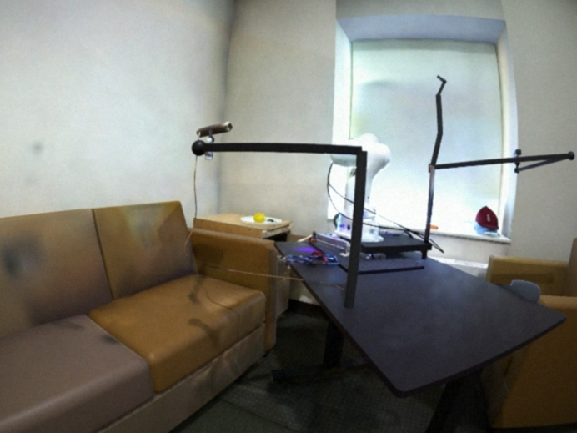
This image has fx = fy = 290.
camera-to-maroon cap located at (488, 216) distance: 5.2ft
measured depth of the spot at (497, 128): 5.6ft
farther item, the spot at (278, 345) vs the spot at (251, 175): the spot at (251, 175)
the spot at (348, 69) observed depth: 7.0ft
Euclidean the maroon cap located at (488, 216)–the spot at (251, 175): 5.7ft
